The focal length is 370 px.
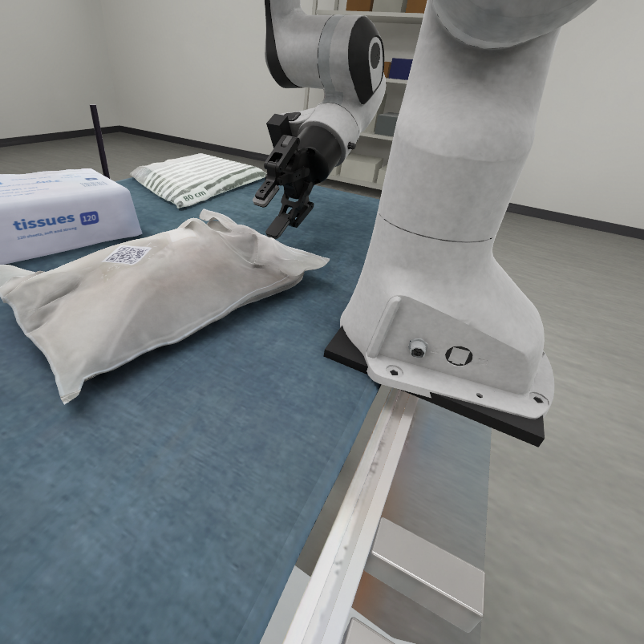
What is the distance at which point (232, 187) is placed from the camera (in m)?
0.800

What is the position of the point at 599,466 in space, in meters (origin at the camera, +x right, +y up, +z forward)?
(0.860, -0.441, 1.294)

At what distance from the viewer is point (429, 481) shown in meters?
1.154

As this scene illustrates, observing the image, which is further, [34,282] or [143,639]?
[34,282]

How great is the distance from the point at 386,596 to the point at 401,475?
309 millimetres

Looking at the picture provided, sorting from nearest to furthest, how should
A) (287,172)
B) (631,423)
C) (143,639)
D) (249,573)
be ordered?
(143,639) → (249,573) → (287,172) → (631,423)

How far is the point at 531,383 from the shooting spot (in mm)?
372

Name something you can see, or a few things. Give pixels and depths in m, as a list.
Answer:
- white tissue pack (20,232): 0.446 m
- off-white bag (155,307): 0.355 m

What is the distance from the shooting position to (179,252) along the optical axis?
0.407 meters

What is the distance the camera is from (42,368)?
32.8 cm

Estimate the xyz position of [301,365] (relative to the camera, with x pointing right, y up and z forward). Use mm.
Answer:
(-23, -42, 382)

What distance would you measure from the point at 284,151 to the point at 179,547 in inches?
17.55

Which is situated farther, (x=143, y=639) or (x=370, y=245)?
(x=370, y=245)

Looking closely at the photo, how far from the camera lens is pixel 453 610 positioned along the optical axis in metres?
0.280

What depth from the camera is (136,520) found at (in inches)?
9.60

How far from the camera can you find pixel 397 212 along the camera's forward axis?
1.065ft

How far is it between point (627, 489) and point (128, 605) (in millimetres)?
1478

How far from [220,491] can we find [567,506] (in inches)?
48.59
